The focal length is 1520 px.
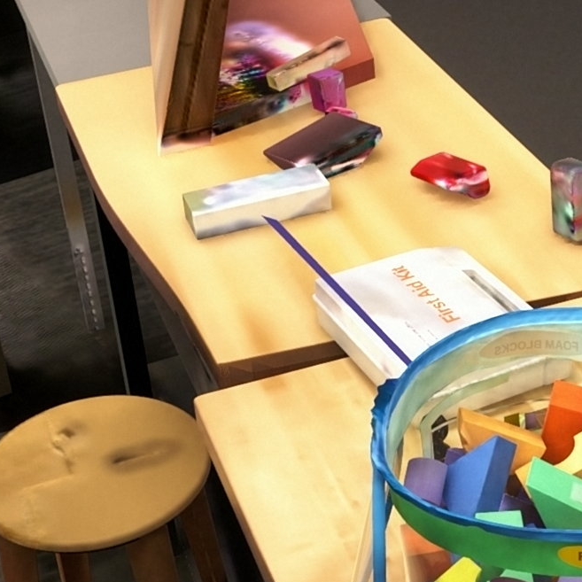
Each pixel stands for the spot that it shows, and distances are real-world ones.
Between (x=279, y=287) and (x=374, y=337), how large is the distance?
263mm

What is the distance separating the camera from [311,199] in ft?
6.781

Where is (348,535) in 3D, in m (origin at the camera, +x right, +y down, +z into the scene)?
(0.057, 0.240, 1.509)

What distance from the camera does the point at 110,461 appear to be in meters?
2.187

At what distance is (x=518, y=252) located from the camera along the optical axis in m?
1.939

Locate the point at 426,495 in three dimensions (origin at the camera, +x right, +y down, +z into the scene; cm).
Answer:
(10.9, 16.4, 122.9)

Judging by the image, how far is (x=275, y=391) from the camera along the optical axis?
1.732 meters

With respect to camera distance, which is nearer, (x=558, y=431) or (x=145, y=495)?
(x=558, y=431)

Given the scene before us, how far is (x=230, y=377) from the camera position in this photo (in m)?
1.803

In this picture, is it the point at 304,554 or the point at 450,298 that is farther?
the point at 450,298

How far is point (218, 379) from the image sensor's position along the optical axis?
5.926ft

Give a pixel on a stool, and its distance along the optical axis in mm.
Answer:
(87, 477), 2162 mm

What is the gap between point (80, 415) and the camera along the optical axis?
228.9cm

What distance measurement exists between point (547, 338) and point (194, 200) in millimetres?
859

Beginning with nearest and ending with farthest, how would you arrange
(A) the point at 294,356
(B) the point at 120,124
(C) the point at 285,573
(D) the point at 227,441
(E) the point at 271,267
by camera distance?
(C) the point at 285,573
(D) the point at 227,441
(A) the point at 294,356
(E) the point at 271,267
(B) the point at 120,124

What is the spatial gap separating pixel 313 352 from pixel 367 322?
0.118 meters

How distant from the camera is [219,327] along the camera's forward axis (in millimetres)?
1858

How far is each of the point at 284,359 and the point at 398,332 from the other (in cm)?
17.4

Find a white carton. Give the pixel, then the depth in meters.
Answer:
(303,182), 2.075 meters
